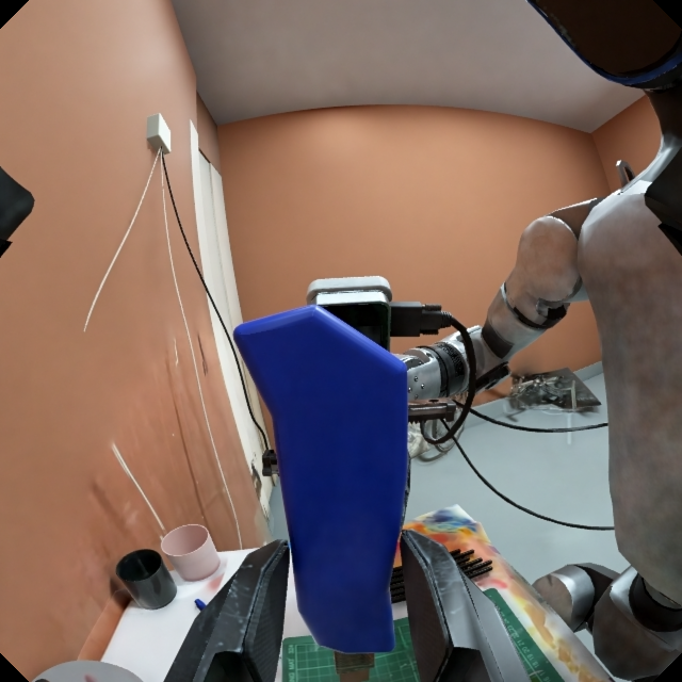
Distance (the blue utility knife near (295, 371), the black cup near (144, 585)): 15 in
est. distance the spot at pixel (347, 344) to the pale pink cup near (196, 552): 15 in
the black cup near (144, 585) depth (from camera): 9 in
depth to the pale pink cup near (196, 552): 12 in
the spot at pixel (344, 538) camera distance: 3 in
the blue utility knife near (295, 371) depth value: 3 in
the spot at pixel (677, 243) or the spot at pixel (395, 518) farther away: the spot at pixel (395, 518)
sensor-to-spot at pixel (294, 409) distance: 3 in
